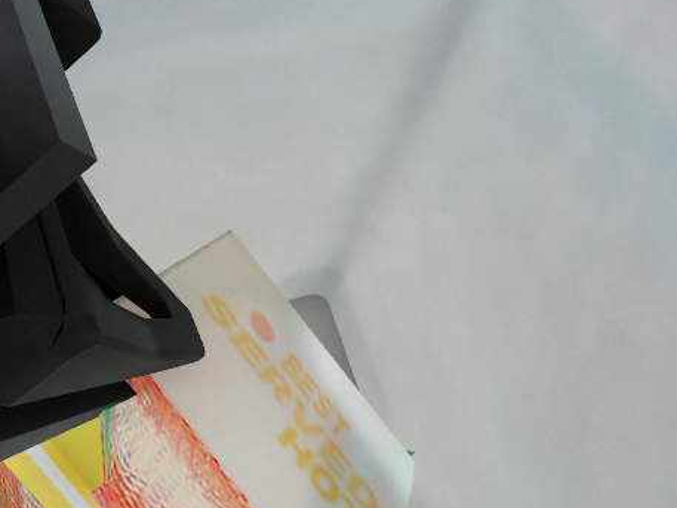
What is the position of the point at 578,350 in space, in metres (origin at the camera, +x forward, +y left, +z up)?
(0.211, -0.062, -0.025)

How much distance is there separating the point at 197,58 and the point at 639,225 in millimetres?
115

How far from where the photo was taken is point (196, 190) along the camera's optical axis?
274 mm

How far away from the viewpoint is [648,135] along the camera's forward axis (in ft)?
0.55

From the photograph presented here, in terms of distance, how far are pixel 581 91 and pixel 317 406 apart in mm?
118

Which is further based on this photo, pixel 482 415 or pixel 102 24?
pixel 482 415

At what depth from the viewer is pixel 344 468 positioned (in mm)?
231

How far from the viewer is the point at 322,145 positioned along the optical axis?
0.28 meters

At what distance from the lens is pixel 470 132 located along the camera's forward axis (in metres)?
0.24

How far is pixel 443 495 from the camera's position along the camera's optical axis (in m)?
0.33

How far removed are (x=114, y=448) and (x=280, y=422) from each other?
0.204 ft

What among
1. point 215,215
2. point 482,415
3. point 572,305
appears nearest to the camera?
point 572,305

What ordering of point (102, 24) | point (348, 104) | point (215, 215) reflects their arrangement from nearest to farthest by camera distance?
point (102, 24)
point (348, 104)
point (215, 215)

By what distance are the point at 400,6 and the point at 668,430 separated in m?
0.12

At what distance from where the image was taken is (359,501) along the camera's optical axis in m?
0.23

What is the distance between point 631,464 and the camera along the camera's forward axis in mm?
201

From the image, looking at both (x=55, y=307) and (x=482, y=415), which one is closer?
(x=55, y=307)

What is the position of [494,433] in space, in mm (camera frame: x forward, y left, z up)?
(271, -52, -60)

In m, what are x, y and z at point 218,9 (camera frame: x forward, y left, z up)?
(0.193, 0.029, 0.059)

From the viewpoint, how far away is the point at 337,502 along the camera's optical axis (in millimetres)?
213

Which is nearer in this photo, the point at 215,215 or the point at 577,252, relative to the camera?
the point at 577,252

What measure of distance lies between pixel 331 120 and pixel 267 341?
0.246 feet
